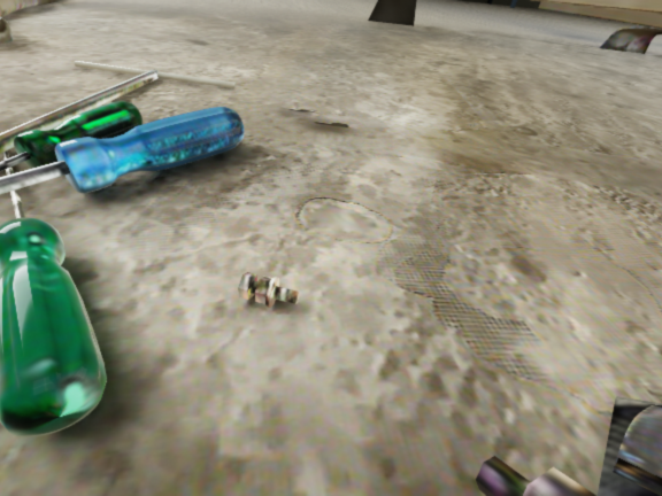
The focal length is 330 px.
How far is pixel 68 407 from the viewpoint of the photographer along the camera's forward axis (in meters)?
0.087

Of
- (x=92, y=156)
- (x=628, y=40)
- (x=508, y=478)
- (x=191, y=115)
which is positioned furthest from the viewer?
(x=628, y=40)

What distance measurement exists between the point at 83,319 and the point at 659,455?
0.159m

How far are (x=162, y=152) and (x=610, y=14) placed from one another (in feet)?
3.213

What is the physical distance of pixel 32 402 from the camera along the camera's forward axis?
80mm

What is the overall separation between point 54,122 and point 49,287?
213 mm

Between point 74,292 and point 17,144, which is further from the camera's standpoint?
point 17,144

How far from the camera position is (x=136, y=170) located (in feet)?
0.652

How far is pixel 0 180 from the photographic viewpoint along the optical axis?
0.488 feet

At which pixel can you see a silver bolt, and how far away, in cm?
(269,287), 13.8 cm

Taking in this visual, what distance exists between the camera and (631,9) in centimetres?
44.9

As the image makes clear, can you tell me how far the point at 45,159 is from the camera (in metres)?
0.191

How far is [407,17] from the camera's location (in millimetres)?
1180

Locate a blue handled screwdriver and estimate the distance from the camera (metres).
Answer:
(202, 137), 0.223 metres

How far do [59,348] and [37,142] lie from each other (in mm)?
172

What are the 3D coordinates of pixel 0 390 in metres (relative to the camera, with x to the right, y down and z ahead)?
(-0.092, 0.039, 0.080)

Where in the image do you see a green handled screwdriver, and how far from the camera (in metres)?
(33, 284), 0.103 metres

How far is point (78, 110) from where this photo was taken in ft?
0.855

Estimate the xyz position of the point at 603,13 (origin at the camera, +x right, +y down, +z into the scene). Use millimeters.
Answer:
(573, -507, 776)

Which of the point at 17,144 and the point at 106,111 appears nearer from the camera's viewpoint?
the point at 17,144
